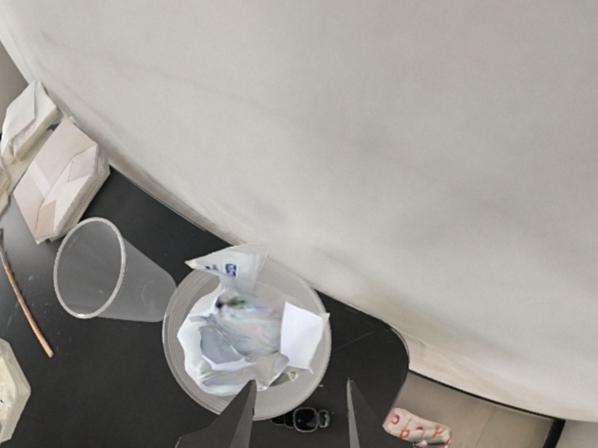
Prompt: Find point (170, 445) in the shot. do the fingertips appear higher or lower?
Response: Higher

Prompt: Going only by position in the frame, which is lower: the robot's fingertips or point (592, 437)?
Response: Point (592, 437)

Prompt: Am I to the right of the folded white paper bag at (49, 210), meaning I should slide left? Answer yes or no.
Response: Yes

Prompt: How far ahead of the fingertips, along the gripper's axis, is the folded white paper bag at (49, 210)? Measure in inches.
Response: 8.0 in

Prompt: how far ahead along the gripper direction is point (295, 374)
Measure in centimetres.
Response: 7.2 cm

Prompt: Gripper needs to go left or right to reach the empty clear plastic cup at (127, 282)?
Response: Left

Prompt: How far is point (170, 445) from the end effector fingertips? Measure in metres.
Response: 0.260 m

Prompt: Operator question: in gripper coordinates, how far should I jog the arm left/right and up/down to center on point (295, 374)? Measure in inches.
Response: Left 0.3 in, down 2.4 in

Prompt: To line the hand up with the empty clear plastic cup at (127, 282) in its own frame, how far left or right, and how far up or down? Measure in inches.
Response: Left 5.3 in, down 0.5 in

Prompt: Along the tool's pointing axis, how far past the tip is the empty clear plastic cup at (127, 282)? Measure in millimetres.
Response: 93 mm

